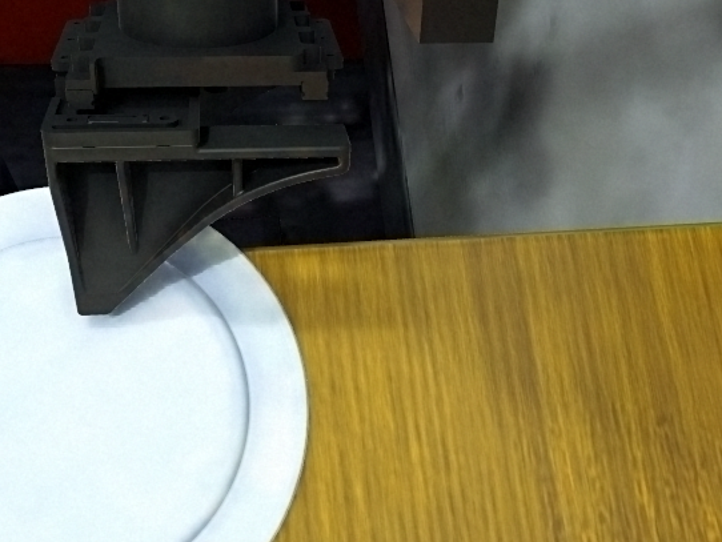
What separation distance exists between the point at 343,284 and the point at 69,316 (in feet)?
0.367

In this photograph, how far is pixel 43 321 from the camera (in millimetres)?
365

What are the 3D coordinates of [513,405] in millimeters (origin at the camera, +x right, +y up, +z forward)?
(63, -56, 394)

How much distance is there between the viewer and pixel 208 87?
33.1 cm

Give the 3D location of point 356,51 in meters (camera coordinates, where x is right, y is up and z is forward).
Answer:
(-0.007, 0.312, 1.358)

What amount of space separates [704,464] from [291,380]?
0.176 meters

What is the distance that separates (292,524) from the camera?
0.365 meters

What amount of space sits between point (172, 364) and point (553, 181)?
41.6cm

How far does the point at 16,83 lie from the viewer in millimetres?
1260

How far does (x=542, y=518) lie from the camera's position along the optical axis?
0.381 metres

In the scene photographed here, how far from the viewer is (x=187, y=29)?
31.9cm

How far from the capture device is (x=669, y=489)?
0.393 metres

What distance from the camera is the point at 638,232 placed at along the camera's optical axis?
1.407ft

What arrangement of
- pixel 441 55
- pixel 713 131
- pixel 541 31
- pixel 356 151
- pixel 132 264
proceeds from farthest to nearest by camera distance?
1. pixel 356 151
2. pixel 441 55
3. pixel 541 31
4. pixel 713 131
5. pixel 132 264

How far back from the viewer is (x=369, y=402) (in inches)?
15.17

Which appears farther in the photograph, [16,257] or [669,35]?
[669,35]

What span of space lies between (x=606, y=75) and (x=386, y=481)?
34.8 centimetres

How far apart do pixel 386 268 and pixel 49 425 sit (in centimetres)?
15.1

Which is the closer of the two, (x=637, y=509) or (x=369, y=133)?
(x=637, y=509)

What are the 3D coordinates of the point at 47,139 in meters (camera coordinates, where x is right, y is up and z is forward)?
(-0.100, 0.042, 0.300)

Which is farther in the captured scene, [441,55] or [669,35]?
[441,55]

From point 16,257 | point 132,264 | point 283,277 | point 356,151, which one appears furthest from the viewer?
point 356,151

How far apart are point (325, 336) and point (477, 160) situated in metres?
0.520
